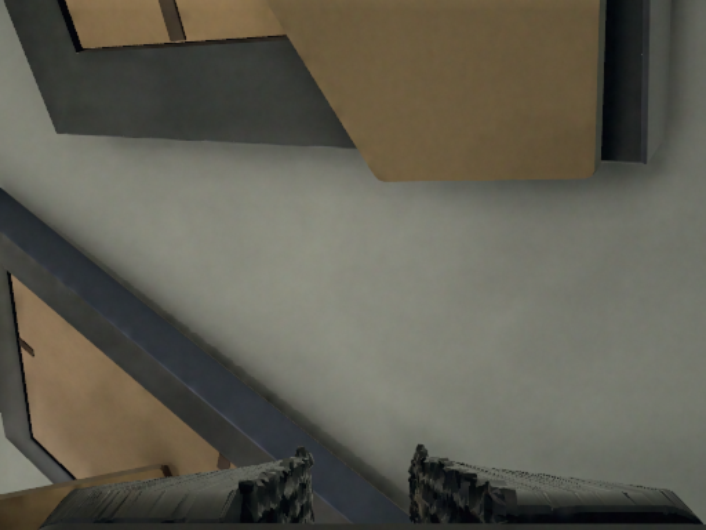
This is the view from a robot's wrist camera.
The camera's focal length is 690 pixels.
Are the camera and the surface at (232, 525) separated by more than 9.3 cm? Nope.
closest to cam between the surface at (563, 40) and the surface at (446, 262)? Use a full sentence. Out of the surface at (563, 40) and the surface at (446, 262), closest to the camera is the surface at (563, 40).
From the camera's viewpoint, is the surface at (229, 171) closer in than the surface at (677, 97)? Nope.
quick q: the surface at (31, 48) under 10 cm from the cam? Nope.
